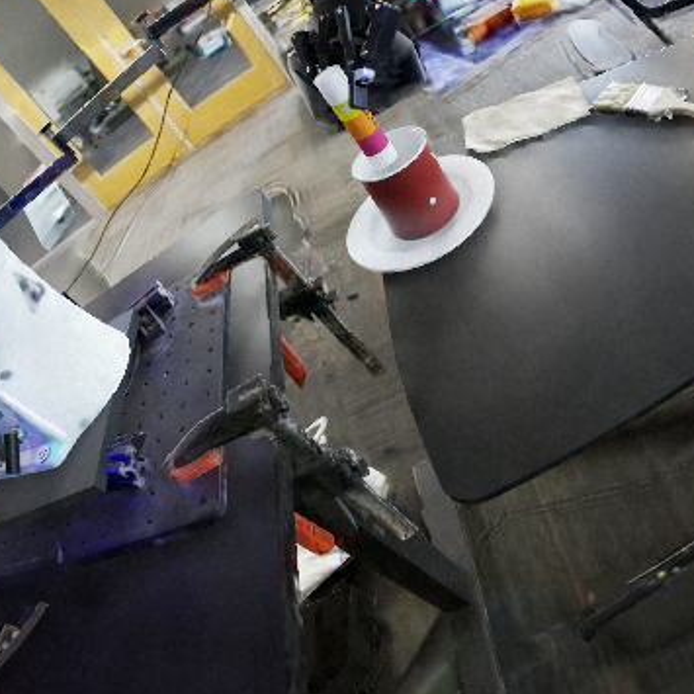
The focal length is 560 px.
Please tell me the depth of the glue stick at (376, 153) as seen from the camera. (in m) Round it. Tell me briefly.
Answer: Depth: 0.55 metres.
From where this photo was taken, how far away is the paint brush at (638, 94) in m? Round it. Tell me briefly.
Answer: Around 0.54 metres.
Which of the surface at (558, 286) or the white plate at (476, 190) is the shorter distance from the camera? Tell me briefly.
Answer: The surface at (558, 286), by the look of it.
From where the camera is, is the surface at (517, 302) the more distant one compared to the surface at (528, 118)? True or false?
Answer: False
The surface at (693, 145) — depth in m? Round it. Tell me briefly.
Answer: 0.47 metres, roughly.
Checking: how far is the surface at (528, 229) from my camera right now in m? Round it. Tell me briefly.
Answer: Roughly 0.54 metres.
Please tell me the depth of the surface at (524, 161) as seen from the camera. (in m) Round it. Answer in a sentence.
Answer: It's roughly 0.60 metres from the lens.
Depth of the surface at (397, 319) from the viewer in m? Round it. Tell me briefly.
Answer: Looks like 0.56 metres.
